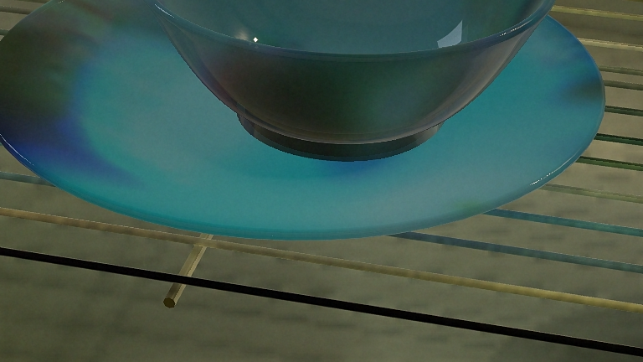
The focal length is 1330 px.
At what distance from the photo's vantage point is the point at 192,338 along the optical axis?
486 mm

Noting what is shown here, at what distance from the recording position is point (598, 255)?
534 millimetres

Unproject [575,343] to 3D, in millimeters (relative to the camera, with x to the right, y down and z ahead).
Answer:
(74, 47, 385)

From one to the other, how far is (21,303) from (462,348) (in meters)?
0.167

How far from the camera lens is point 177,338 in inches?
19.13

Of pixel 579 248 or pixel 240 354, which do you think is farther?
pixel 579 248

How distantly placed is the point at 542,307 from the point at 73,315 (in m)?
0.177

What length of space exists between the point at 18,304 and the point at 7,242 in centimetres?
4.3

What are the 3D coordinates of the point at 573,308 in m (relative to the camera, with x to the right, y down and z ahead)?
(0.096, 0.048, 0.503)

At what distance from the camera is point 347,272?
52.2 cm

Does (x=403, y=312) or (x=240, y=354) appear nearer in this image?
(x=403, y=312)

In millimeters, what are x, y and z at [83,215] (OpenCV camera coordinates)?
(-100, 15, 556)

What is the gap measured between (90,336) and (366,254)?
0.116m

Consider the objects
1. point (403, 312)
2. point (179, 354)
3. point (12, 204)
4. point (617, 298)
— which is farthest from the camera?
point (12, 204)

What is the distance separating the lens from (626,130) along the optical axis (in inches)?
24.48

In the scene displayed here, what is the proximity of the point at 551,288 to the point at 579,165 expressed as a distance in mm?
97

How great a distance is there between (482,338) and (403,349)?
0.030 metres

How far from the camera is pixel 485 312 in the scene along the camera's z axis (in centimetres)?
50.1

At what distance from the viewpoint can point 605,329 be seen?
49.2cm

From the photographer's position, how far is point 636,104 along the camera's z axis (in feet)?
2.112

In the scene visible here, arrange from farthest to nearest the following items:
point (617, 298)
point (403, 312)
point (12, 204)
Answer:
point (12, 204) > point (617, 298) > point (403, 312)

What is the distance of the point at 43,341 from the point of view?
48.4cm

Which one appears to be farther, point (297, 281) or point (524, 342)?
point (297, 281)
